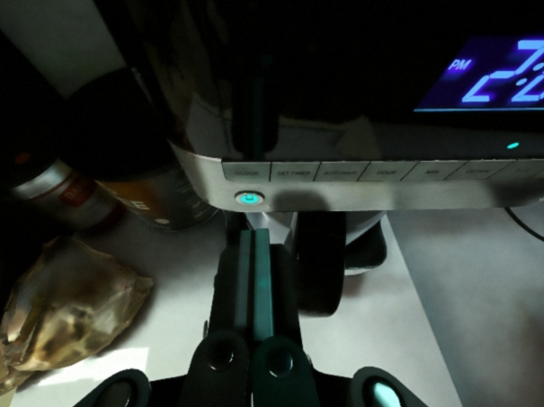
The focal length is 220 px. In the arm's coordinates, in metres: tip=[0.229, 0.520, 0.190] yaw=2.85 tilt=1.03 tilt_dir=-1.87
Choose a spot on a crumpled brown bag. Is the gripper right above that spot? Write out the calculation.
Crumpled brown bag: pixel (84, 286)
Going straight down, the gripper lands at: (255, 292)
Gap right in the image ≈ -0.189 m
Gap up in the image ≈ 0.003 m
Image right, in the arm's axes = (cos(yaw), sin(yaw)) = (cos(2.85), sin(2.85)) = (-0.958, 0.287)
Image up, in the arm's axes = (-sin(yaw), cos(yaw)) = (-0.287, -0.958)
Move = gap right × image right + gap up × image up = -0.189 × (-0.958, 0.287) + 0.003 × (-0.287, -0.958) = (0.180, -0.057) m
New position = tip + move = (0.229, 0.520) + (0.180, -0.057) = (0.409, 0.463) m
Length of the move = √(0.180² + (-0.057)²) = 0.189 m
Lined up (within 0.02 m)? 0.189 ≥ 0.02, so no
